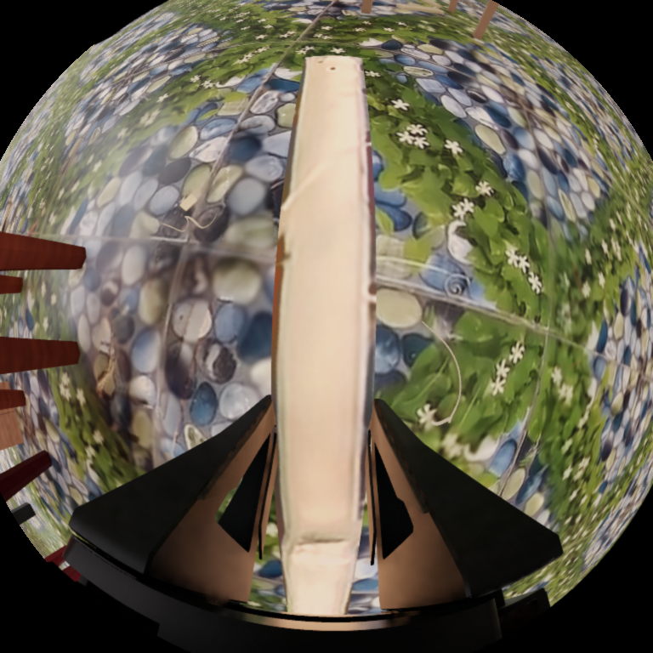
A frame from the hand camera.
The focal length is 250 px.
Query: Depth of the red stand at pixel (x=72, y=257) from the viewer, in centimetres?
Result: 19.5
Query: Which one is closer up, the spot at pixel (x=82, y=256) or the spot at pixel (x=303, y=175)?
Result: spot at pixel (x=303, y=175)
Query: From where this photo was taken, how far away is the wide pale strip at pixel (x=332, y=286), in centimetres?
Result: 8.9
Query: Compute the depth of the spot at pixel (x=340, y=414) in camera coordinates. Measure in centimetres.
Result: 8.8
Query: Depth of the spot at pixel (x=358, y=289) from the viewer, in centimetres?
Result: 9.0
